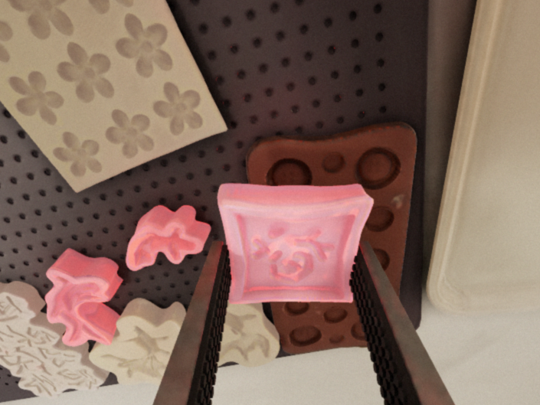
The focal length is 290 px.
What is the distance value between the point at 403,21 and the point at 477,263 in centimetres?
19.4

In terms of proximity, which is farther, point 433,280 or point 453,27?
point 433,280

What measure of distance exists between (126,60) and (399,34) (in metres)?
0.146

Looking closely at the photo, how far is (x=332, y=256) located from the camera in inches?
5.19

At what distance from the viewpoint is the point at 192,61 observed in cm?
15.6

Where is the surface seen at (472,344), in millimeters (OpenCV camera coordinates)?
(207, 145, 293)

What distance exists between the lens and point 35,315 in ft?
0.811

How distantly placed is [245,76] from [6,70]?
0.125m

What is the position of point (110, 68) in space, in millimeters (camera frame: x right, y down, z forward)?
(-84, -71, 158)

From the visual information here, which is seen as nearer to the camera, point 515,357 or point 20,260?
point 20,260

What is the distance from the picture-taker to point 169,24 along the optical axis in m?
0.148

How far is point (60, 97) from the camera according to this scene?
167mm

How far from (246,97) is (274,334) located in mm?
204

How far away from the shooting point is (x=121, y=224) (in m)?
0.219

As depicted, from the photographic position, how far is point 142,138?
0.180 metres

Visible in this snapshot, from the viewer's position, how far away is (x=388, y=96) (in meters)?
0.175

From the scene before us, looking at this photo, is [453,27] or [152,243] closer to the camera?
[453,27]

